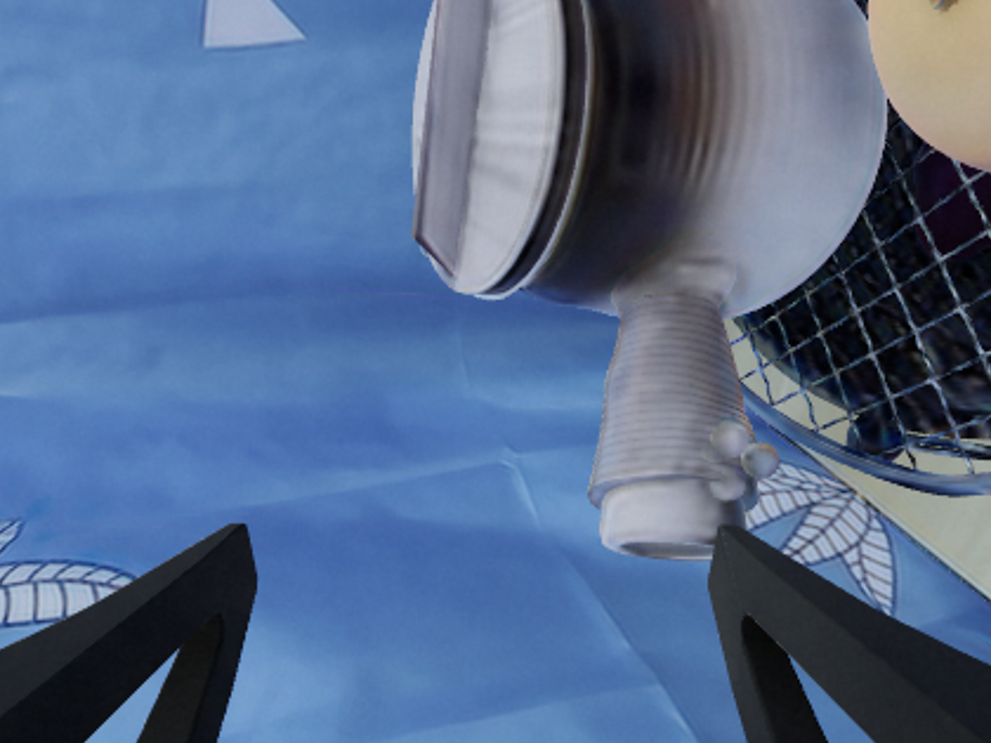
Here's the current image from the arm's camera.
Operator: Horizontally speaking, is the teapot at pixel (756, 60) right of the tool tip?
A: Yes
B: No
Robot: A
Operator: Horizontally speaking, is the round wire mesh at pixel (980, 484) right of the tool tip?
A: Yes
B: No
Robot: A
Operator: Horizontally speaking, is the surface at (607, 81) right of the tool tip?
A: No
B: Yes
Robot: B
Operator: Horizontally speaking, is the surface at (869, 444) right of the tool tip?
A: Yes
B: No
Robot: A
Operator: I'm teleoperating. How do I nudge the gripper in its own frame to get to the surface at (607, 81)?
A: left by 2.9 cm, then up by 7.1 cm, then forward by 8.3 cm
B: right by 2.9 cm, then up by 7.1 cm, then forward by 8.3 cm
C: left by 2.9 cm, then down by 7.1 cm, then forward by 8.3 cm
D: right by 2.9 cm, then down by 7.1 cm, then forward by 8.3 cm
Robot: B
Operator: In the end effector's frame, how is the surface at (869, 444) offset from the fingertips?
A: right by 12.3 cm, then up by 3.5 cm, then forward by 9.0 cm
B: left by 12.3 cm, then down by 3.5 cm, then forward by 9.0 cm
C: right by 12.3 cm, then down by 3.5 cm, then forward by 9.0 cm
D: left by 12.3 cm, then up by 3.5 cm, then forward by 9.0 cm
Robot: C
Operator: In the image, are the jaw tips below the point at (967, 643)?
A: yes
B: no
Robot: B
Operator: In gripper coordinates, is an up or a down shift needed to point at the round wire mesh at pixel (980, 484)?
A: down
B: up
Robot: A
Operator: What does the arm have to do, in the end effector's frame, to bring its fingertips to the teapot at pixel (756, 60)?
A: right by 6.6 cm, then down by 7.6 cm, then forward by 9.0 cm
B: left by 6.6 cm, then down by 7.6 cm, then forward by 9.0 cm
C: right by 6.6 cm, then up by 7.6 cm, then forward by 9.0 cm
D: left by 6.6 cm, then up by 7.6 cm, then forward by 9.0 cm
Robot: C
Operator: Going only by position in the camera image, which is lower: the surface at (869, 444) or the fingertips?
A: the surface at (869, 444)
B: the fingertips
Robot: B
